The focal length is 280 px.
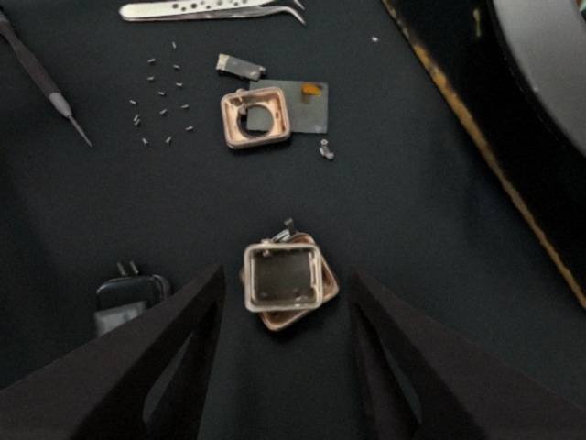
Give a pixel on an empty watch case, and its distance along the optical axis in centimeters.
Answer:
(294, 269), 14.4 centimeters

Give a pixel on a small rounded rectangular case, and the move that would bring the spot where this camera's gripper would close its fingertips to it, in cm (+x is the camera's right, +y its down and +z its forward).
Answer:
(124, 270), offset (-8.9, 0.4, 3.8)

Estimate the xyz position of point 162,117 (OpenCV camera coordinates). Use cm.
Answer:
(-8.2, -6.4, 17.7)

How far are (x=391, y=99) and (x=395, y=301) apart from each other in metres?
0.15

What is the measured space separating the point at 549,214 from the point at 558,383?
0.09 m

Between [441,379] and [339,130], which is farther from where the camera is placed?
[339,130]

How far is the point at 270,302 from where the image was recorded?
14.0cm

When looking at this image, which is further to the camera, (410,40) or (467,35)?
(410,40)

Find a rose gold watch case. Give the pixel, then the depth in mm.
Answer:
[230,104], 175 mm

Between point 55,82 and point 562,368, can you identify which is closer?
point 562,368

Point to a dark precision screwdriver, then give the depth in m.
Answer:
[62, 105], 0.169 m

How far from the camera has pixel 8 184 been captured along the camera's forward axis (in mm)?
170

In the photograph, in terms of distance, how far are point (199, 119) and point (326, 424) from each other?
7.48 inches

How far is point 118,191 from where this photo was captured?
169 mm

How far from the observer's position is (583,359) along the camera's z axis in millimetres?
158

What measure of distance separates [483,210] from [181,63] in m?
0.21

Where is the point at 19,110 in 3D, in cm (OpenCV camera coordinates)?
(-17.0, -6.8, 17.6)

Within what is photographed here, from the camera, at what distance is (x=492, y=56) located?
0.478ft

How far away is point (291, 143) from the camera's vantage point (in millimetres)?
176

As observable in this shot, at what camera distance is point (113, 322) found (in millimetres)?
139

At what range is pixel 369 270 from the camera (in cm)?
16.4

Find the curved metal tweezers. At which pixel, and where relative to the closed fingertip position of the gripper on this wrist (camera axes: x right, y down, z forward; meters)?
(249,9), offset (-0.026, -0.163, 0.072)
